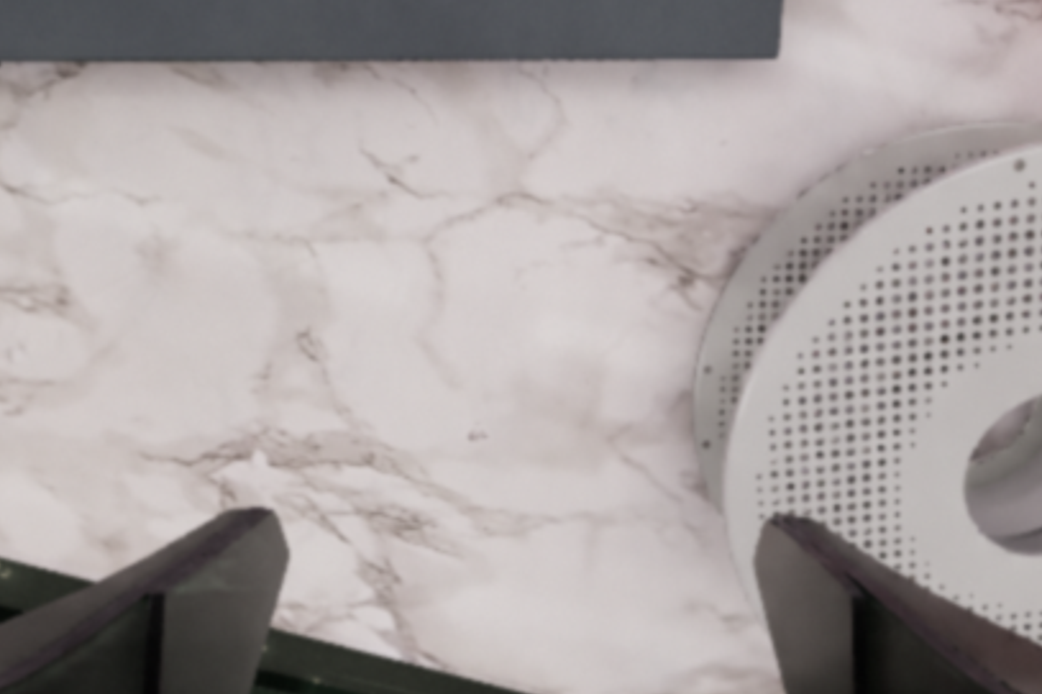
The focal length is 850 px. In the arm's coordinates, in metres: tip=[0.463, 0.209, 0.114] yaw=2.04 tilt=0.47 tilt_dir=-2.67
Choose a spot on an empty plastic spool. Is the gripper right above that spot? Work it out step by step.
Empty plastic spool: at (917, 408)
Going straight down, the gripper lands at: (537, 269)
Gap right in the image ≈ 0.113 m
Gap up in the image ≈ -0.025 m
Image right, in the arm's axes = (cos(yaw), sin(yaw)) = (cos(2.04), sin(2.04)) = (-0.452, 0.892)
Image up, in the arm's axes = (-sin(yaw), cos(yaw)) = (-0.892, -0.452)
Move = gap right × image right + gap up × image up = 0.113 × (-0.452, 0.892) + (-0.025) × (-0.892, -0.452) = (-0.029, 0.112) m
New position = tip + move = (0.463, 0.209) + (-0.029, 0.112) = (0.434, 0.321) m
Distance to move = √((-0.029)² + 0.112²) = 0.116 m
Lined up (within 0.02 m)? 0.116 ≥ 0.02, so no
